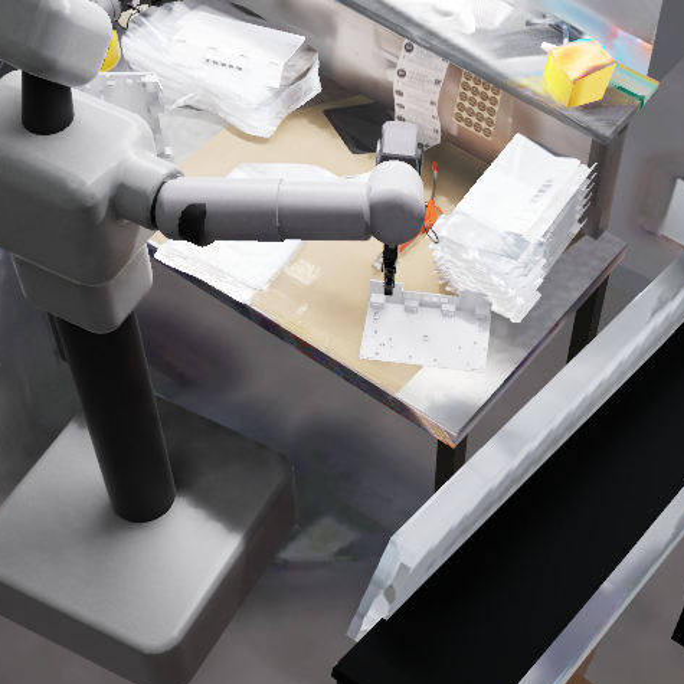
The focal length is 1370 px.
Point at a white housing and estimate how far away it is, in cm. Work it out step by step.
Pixel: (429, 318)
Opposite edges: (365, 319), (489, 333)
Apparent span = √((489 − 365)² + (333 − 319)²) = 125 px
Real span ≈ 22.0 cm
Depth = focal length × real span / apparent span = 1370 × 22.0 / 125 = 241.1 cm
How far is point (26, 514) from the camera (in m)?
2.72
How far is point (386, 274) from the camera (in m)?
2.37
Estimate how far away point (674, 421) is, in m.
2.03
